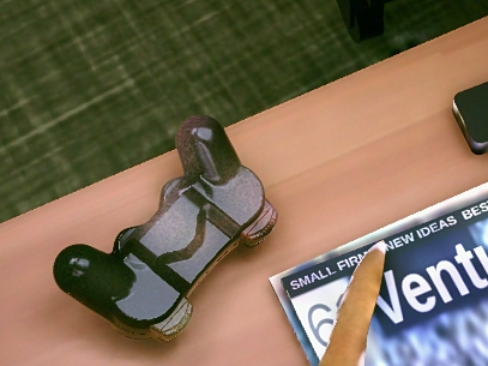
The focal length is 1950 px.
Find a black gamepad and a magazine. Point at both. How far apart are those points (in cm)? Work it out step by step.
Black gamepad: at (166, 281), depth ≈ 124.8 cm
Magazine: at (458, 203), depth ≈ 130.5 cm
Gap in the image plane ≈ 19.9 cm
Depth gap = 130.5 − 124.8 = 5.7 cm
Straight-line distance = √(gap in the image plane² + depth gap²) = √(19.9² + 5.7²) = 20.7 cm
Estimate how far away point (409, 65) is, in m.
1.359
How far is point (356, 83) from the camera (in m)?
1.354
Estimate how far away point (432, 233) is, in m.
1.290
